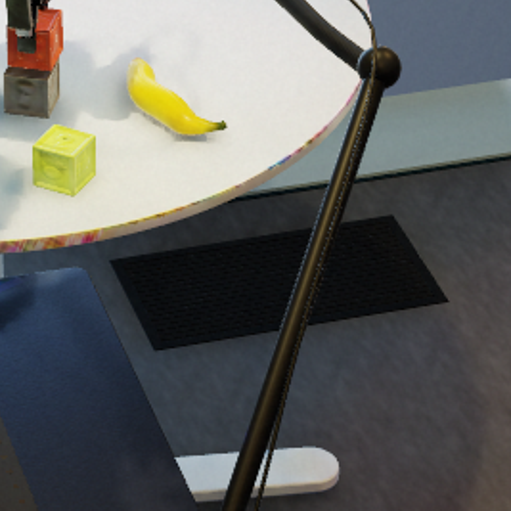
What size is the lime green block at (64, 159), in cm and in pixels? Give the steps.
Real span: about 7.7 cm
Edges: (64, 126), (64, 192)
Apparent span = 192 - 126 = 66 px
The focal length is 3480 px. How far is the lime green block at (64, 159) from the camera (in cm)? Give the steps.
Distance = focal length * real span / apparent span = 3480 * 7.7 / 66 = 406.0 cm
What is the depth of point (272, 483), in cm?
460.9
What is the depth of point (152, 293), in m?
5.049
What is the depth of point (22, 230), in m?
3.858
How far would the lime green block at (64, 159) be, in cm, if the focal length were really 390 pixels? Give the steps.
Distance = focal length * real span / apparent span = 390 * 7.7 / 66 = 45.5 cm
